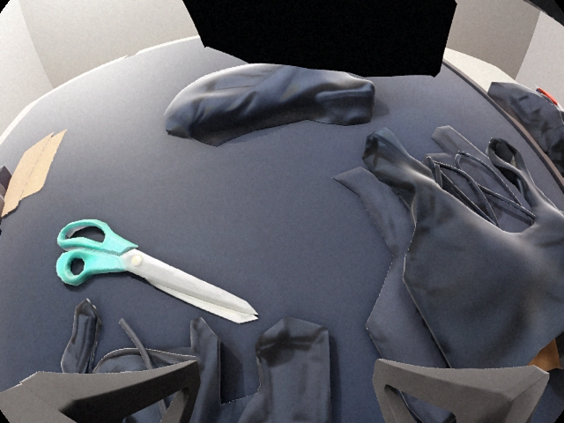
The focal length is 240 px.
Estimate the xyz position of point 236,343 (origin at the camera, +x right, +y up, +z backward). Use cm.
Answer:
(-3.2, -9.2, -14.7)

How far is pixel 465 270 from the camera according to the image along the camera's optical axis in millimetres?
118

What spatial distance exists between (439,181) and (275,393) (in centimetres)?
23.0

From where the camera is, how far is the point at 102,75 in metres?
0.517

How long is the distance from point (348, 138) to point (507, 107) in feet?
1.601

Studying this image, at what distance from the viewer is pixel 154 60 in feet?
1.664

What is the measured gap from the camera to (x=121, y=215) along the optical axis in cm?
20.9

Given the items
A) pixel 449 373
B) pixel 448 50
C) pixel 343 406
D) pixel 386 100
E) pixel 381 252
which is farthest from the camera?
pixel 448 50

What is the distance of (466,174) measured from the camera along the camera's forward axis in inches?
8.56

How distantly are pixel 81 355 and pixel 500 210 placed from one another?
1.443ft

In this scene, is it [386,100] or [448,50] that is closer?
[386,100]

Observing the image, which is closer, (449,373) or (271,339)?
(449,373)

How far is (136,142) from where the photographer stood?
27.9 centimetres

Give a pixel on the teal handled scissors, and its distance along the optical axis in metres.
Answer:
(231, 310), 0.158 metres

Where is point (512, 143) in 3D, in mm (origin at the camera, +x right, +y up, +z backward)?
(450, 133, -294)

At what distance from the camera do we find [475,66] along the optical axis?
23.35 inches

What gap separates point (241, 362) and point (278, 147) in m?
0.213

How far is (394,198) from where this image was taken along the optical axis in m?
0.210

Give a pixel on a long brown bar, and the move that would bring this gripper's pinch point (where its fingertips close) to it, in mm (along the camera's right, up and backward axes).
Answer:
[452,68], offset (494, 493, -385)
